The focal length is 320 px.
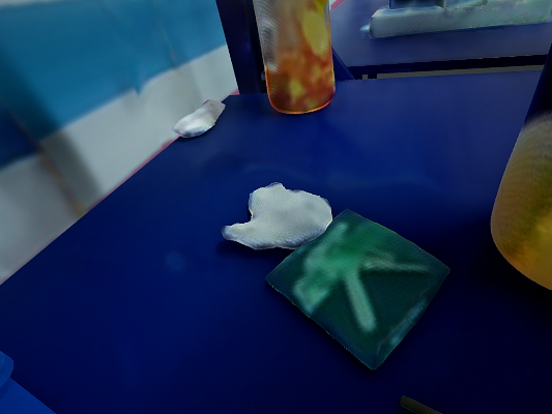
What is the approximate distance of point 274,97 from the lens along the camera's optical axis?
0.898 feet

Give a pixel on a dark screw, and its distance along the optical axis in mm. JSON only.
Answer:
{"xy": [406, 404], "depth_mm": 88}

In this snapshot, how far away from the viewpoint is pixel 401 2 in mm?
457

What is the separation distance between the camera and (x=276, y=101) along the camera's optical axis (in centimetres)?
27.6

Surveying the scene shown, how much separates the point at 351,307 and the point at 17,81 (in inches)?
9.91

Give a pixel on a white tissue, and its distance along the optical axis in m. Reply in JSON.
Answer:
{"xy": [202, 121], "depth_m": 0.274}

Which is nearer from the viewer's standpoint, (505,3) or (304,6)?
(304,6)

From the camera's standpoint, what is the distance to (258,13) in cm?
24.1

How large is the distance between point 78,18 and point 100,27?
0.065ft

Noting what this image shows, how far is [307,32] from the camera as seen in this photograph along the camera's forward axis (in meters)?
0.236

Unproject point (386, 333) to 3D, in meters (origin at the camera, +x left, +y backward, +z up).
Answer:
(-0.037, -0.103, -0.042)

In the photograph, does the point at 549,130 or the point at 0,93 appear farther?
the point at 0,93

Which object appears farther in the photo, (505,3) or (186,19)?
(505,3)

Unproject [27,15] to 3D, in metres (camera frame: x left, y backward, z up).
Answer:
(0.166, -0.217, 0.129)

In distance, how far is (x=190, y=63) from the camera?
0.378m

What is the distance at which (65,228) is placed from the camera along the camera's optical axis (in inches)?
9.88

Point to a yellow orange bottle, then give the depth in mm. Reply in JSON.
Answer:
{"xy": [294, 88], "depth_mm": 259}

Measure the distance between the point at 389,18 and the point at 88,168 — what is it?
42.7 centimetres

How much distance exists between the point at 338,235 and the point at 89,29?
0.261 m

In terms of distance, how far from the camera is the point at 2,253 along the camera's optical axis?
0.696 ft

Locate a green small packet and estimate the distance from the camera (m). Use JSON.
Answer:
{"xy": [381, 304], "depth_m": 0.112}
